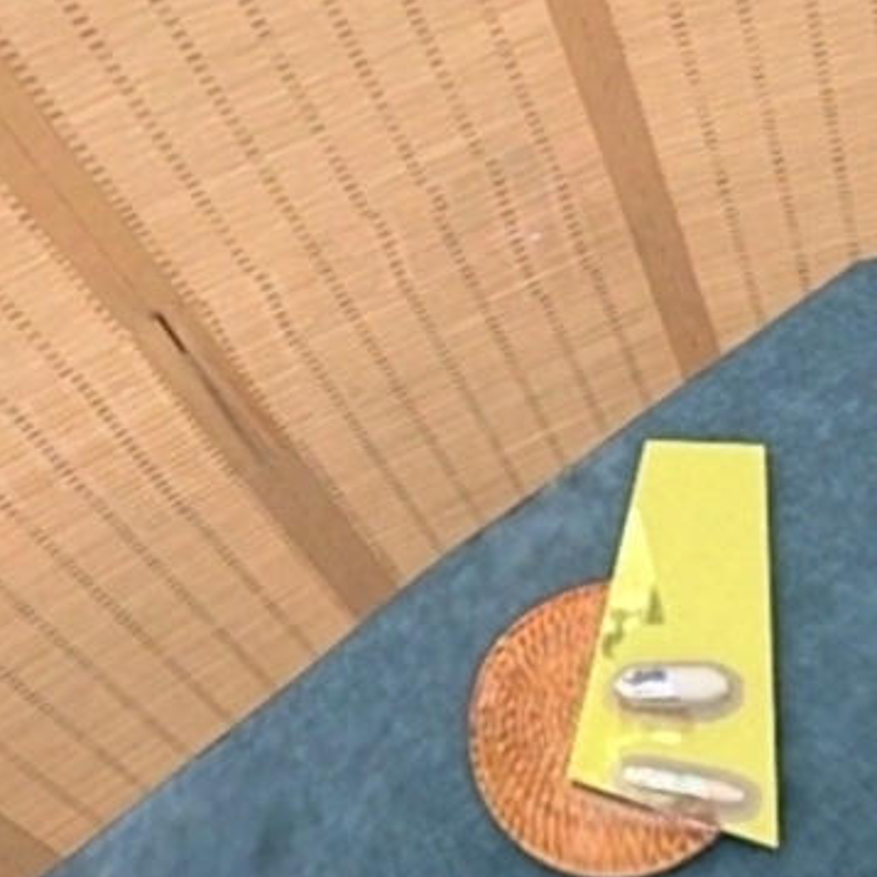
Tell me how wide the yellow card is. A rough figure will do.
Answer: ~9 cm
